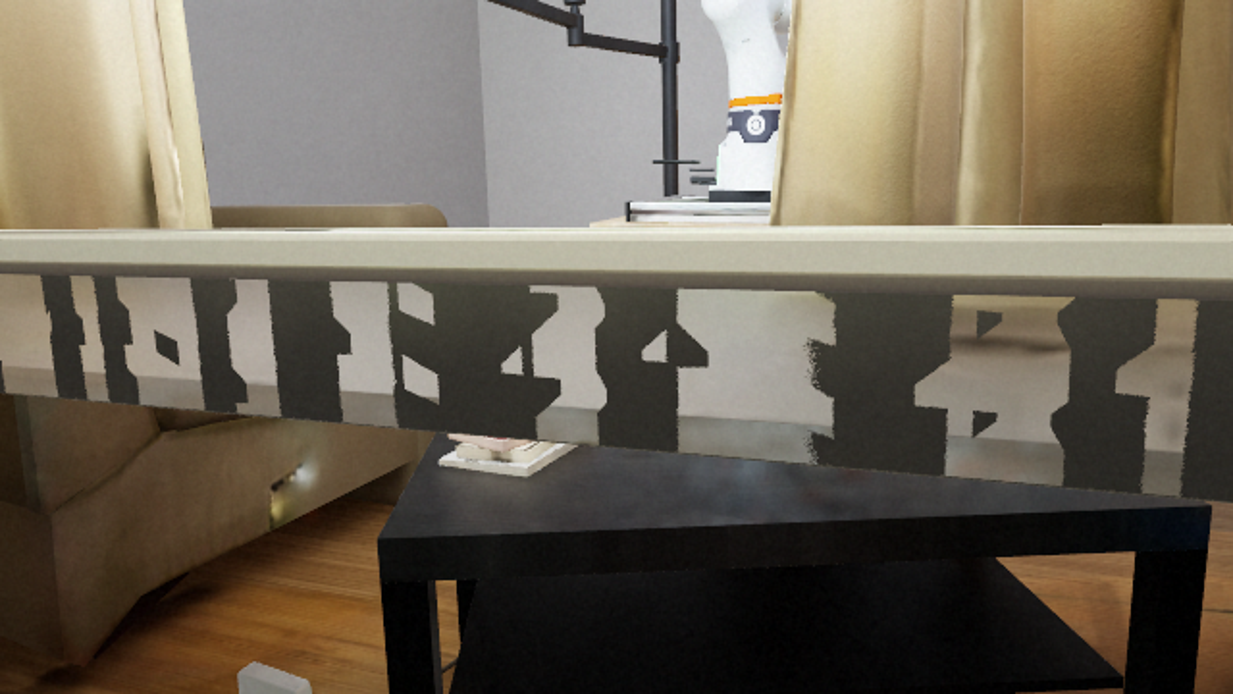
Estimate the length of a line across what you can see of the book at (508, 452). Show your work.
True span ~ 11.4 cm
Edges: (457, 452), (545, 452)
Span in the image = 545 - 457 = 88 px
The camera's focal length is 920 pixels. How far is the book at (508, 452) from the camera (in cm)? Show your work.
Depth = focal length * true span / span in the image = 920 * 11.4 / 88 = 119.2 cm
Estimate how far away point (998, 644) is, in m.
1.16
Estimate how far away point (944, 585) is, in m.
1.33
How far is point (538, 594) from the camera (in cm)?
133.7
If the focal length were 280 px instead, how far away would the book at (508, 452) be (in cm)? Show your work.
Depth = focal length * true span / span in the image = 280 * 11.4 / 88 = 36.3 cm
